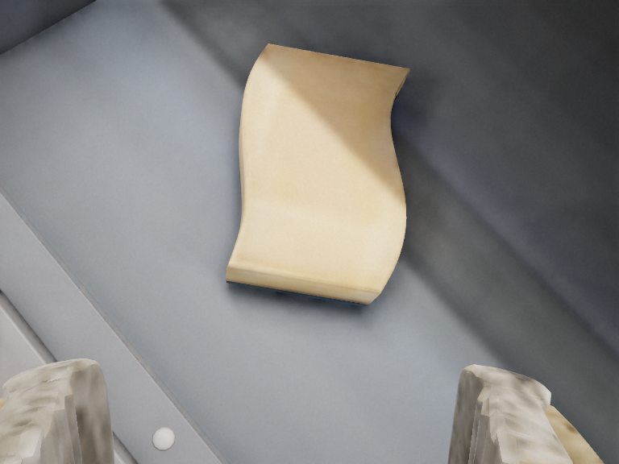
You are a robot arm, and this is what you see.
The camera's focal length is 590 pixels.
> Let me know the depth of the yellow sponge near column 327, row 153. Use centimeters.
26.7 centimeters
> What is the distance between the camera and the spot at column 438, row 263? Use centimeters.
28.7 centimeters
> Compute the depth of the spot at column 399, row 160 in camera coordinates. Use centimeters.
30.3 centimeters
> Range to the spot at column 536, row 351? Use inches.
11.0 inches
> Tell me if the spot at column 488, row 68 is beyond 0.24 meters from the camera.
yes
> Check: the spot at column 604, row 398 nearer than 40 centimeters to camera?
yes
